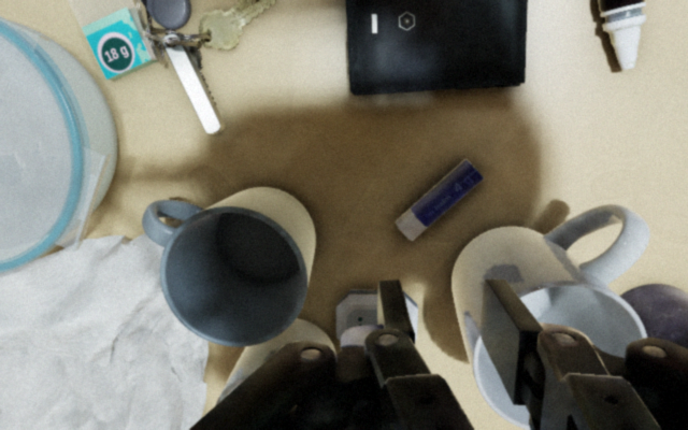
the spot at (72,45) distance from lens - 0.362 meters.
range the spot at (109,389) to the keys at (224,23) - 0.284 meters.
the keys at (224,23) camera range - 0.347 meters.
